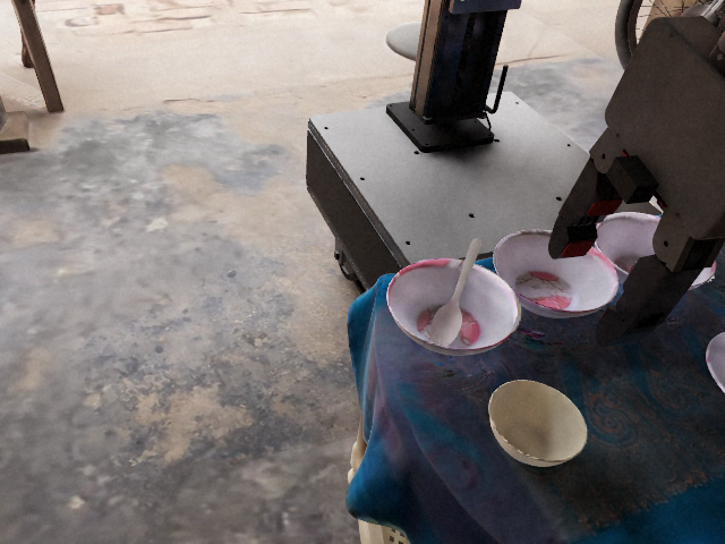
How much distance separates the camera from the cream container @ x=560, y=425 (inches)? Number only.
25.2
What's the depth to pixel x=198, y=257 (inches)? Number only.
61.6
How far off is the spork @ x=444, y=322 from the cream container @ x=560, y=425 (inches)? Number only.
7.2
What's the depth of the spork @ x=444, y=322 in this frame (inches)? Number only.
29.8
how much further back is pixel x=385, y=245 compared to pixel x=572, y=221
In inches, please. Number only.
13.7
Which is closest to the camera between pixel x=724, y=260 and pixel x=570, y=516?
pixel x=570, y=516
